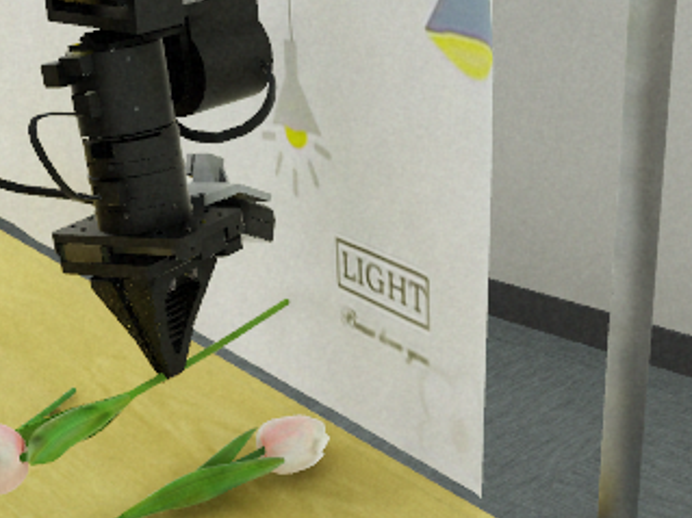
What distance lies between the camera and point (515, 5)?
256.5 centimetres

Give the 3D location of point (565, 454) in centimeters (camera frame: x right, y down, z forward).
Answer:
(38.5, 34.5, 227.1)

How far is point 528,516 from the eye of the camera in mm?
2088

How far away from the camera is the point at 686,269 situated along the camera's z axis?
248.0 cm

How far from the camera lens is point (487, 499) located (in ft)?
7.017

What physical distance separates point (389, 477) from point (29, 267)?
0.503 meters

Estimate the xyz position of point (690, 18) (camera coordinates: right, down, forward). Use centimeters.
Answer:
(60.2, -42.0, 232.7)

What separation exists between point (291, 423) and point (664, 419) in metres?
1.694

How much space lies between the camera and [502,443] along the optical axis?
91.00 inches

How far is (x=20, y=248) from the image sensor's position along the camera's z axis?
1.225 metres

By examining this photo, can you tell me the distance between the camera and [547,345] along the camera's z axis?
105.49 inches

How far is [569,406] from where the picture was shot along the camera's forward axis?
2433mm

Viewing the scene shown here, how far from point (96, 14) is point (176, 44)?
5.5cm

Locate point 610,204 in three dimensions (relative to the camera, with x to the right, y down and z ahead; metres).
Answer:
(0.514, -0.104, 2.551)

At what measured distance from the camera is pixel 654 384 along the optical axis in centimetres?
250.5

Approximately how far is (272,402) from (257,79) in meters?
0.247
